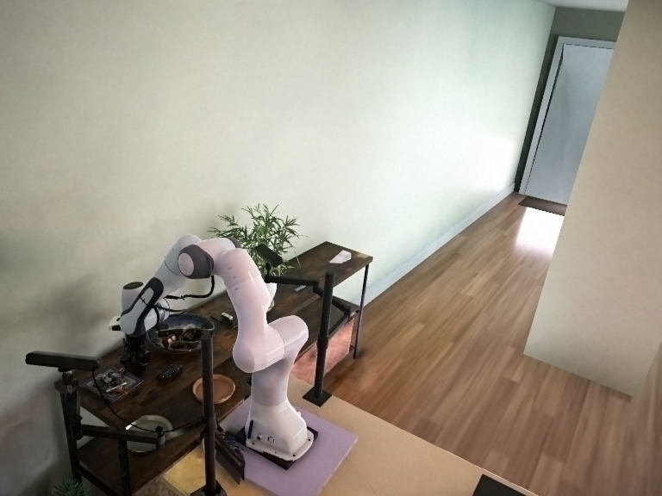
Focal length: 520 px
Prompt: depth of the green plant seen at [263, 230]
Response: I'd estimate 2.21m.

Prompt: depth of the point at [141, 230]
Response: I'd estimate 2.01m.

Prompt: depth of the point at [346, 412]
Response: I'd estimate 1.82m.

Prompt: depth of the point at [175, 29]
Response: I'd estimate 1.88m.

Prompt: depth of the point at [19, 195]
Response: I'd estimate 1.57m.

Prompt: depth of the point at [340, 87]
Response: I'd estimate 2.91m.

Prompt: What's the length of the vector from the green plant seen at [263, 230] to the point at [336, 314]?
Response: Approximately 1.10m.

